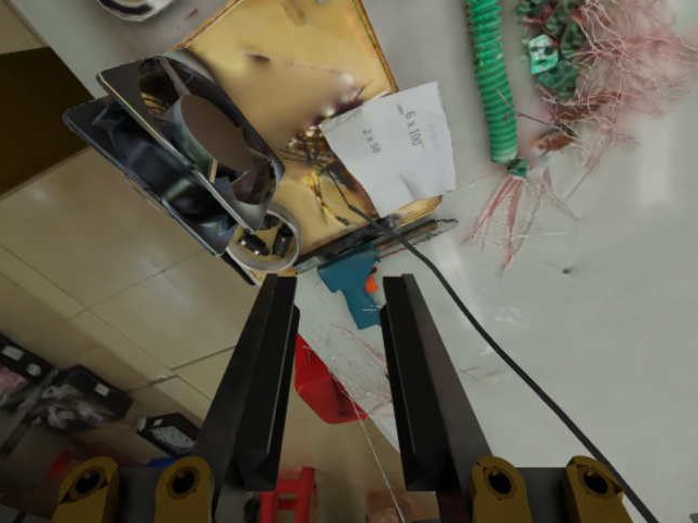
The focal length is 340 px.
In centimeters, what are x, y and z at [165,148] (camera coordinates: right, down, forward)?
(-10.8, -6.6, 19.5)

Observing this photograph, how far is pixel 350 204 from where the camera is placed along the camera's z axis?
1.135ft

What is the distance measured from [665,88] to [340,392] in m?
1.106

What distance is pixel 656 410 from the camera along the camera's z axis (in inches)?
27.44

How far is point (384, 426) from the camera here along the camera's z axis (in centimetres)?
75.2

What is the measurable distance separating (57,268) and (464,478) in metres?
1.906

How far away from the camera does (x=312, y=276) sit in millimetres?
487

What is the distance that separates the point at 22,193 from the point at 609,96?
1729mm

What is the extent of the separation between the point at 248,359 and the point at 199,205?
158mm

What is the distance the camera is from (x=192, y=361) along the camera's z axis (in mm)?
1856

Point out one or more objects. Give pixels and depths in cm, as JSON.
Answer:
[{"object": "black fan", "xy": [196, 159], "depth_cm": 22.4}, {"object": "black housing", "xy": [256, 243], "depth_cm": 36.6}]

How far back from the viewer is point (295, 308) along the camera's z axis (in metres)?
0.138

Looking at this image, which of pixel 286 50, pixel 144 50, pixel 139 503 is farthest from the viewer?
pixel 144 50

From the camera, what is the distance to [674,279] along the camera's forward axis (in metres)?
0.488

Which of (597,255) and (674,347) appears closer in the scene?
(597,255)

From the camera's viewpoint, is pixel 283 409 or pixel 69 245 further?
pixel 69 245

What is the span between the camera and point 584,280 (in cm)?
49.0

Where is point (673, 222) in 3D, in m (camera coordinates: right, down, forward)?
(0.399, -0.048, 0.432)
